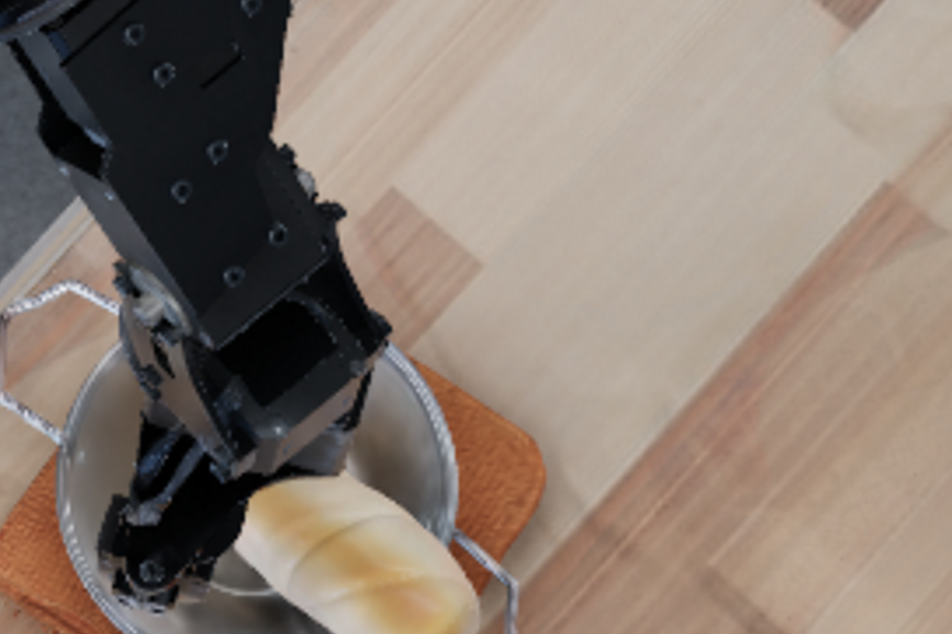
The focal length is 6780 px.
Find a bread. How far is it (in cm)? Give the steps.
Position in the image: (337, 523)
Endpoints: (318, 623), (407, 511)
Size in pixels = √((407 − 318)² + (623 − 511)²) = 143 px
True size ≈ 3.3 cm
Depth = focal length × true size / size in pixels = 6780 × 3.3 / 143 = 156.5 cm
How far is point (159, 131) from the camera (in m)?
1.369
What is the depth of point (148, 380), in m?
1.437
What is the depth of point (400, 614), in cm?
157.8
